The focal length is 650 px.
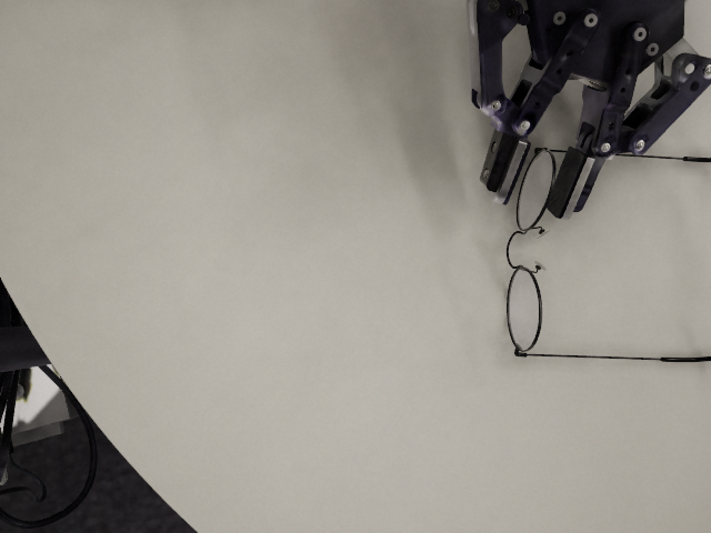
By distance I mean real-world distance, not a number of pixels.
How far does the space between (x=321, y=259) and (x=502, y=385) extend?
5.24 inches

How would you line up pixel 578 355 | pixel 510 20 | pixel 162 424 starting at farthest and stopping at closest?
pixel 162 424
pixel 578 355
pixel 510 20

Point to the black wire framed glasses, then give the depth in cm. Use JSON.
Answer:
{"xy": [524, 293], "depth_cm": 36.5}

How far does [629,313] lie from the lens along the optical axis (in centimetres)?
38.6

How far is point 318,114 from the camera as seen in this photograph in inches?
16.06

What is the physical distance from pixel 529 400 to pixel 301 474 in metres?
0.144

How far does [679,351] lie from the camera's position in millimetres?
383

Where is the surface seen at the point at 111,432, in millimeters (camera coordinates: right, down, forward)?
(-152, 103, 407)

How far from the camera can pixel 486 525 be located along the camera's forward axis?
0.386 meters

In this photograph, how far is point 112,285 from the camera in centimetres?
41.2

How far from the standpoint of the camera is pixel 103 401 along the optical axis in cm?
40.8

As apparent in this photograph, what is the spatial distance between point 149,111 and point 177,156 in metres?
0.034

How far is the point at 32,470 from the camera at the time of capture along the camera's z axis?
1156 mm

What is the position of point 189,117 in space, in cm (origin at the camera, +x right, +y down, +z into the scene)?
(-10.5, -9.5, 41.4)

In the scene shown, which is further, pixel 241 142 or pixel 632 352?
pixel 241 142

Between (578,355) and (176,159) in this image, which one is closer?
(578,355)

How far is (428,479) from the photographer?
39.0cm

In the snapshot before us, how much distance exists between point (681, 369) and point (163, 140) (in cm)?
34.4
